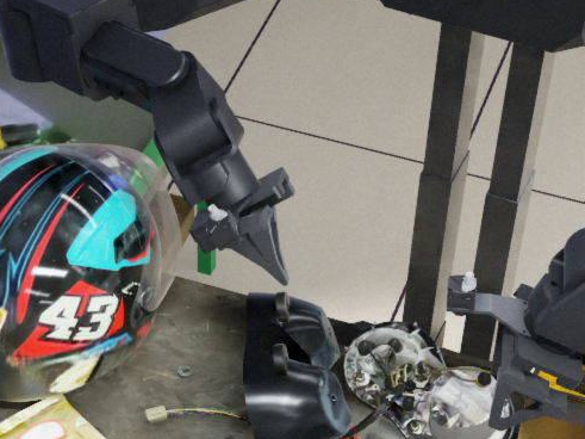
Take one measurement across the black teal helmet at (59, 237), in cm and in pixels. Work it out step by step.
Actual span ~ 27.6 cm
Edge pixels: (59, 143), (59, 394)
Span in pixels = 394 - 143 = 251 px
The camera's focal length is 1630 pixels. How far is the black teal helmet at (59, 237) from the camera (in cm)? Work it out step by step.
Distance from the camera = focal length * actual span / span in pixels = 1630 * 27.6 / 251 = 179.2 cm
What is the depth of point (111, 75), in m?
1.66
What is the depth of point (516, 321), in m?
1.46
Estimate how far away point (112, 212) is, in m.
1.74
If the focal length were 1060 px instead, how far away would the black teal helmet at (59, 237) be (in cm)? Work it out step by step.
Distance from the camera = focal length * actual span / span in pixels = 1060 * 27.6 / 251 = 116.6 cm
